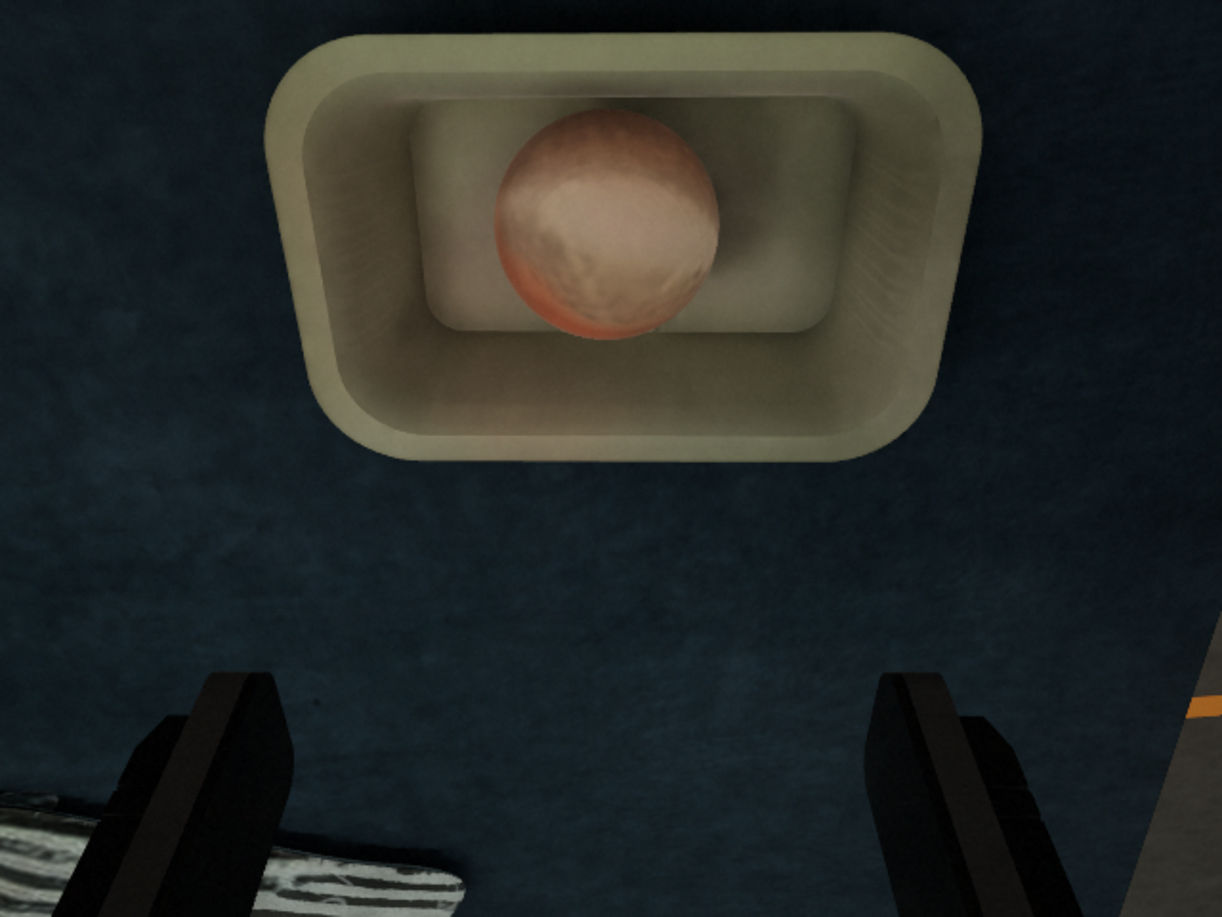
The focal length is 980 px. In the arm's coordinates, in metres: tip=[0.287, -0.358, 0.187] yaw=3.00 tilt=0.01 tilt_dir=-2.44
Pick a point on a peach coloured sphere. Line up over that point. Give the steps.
Peach coloured sphere: pixel (634, 211)
Where the gripper would land: (591, 273)
Gap right in the image ≈ 0.011 m
Gap up in the image ≈ 0.016 m
Image right, in the arm's axes = (cos(yaw), sin(yaw)) = (cos(3.00), sin(3.00)) = (-0.990, 0.141)
Image up, in the arm's axes = (-sin(yaw), cos(yaw)) = (-0.141, -0.990)
Move = gap right * image right + gap up * image up = 0.011 * (-0.990, 0.141) + 0.016 * (-0.141, -0.990) = (-0.013, -0.014) m
New position = tip + move = (0.287, -0.358) + (-0.013, -0.014) = (0.274, -0.372) m
Length of the move = sqrt((-0.013)^2 + (-0.014)^2) = 0.019 m
Lined up already (within 0.02 m)? 0.019 < 0.02, so yes
